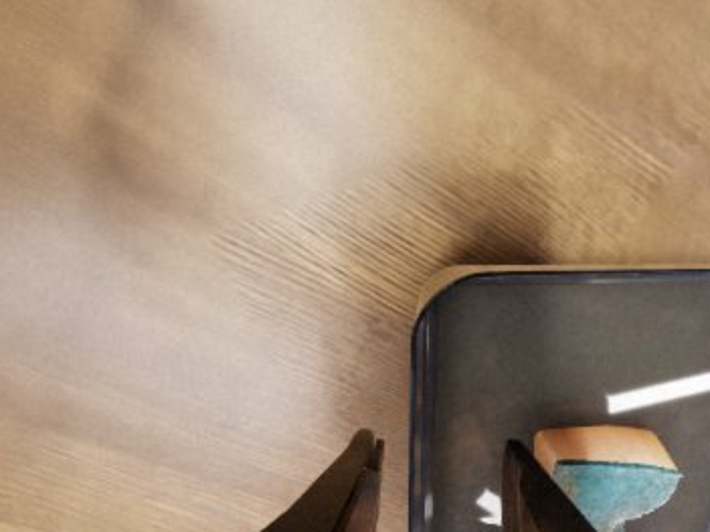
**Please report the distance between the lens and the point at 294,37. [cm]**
Roughly 14.0 cm.

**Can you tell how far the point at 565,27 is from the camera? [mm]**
Roughly 129 mm.

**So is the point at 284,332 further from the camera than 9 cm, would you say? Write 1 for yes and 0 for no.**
1

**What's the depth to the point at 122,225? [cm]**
Roughly 16.2 cm.

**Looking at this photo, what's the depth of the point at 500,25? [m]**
Roughly 0.132 m.

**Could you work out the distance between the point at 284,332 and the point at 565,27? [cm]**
Roughly 15.9 cm.

